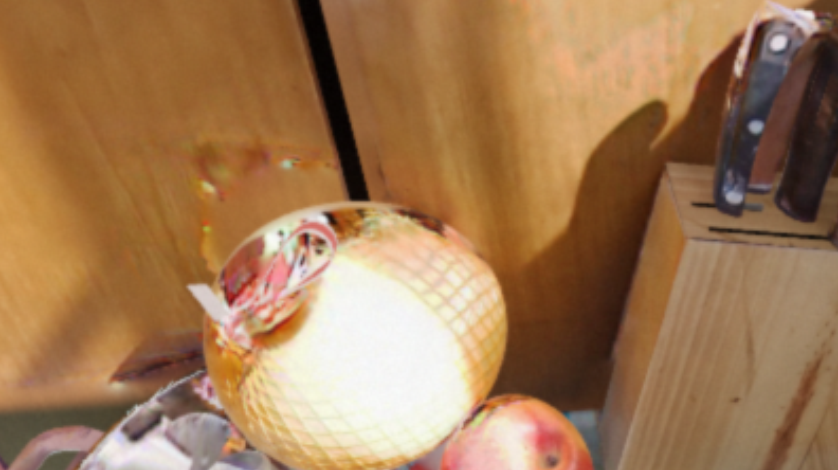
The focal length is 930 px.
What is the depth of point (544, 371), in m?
0.626
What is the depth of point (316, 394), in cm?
43.8
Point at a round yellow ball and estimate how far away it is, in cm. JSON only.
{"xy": [392, 360], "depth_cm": 44.1}
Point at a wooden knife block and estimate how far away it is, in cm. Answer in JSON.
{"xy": [748, 384], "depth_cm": 51.9}
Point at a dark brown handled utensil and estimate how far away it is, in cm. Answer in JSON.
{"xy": [824, 136], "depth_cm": 45.4}
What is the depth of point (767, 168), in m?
0.484
